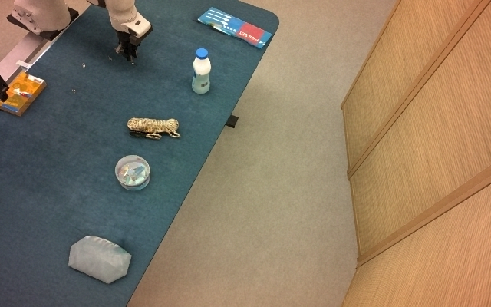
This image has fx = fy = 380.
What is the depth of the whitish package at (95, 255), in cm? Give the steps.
Physical span ≈ 17.7 cm
Endpoints: (71, 245), (127, 270)
Apparent span = sqrt((127 - 71)^2 + (270 - 245)^2) = 61 px
Distance = focal length * physical span / apparent span = 380 * 17.7 / 61 = 110.3 cm
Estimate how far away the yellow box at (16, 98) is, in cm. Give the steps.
Physical span ≈ 15.6 cm
Endpoints: (6, 111), (35, 76)
Apparent span = sqrt((35 - 6)^2 + (111 - 76)^2) = 45 px
Distance = focal length * physical span / apparent span = 380 * 15.6 / 45 = 131.7 cm
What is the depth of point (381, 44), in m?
1.865
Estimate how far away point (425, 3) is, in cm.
147.9
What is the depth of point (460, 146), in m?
1.194
